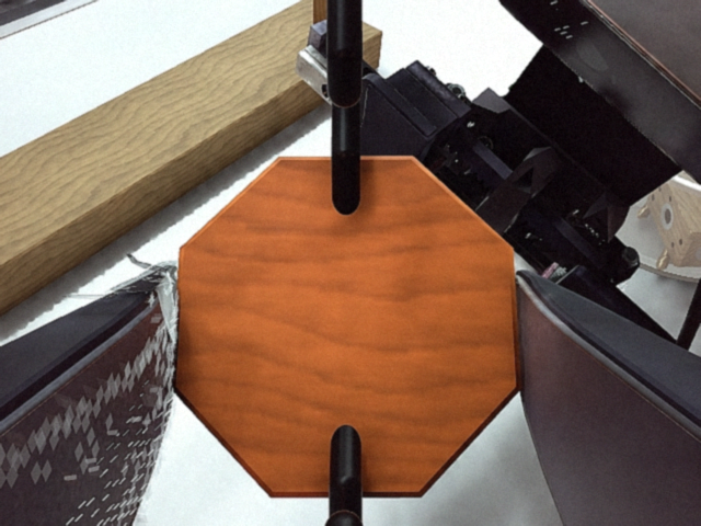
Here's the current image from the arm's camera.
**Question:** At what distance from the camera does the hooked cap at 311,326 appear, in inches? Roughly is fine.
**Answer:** around 4 inches

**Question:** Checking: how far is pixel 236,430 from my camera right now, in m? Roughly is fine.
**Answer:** around 0.09 meters

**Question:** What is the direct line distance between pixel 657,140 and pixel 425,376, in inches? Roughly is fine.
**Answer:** around 3 inches

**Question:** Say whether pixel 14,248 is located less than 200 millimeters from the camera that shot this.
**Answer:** no

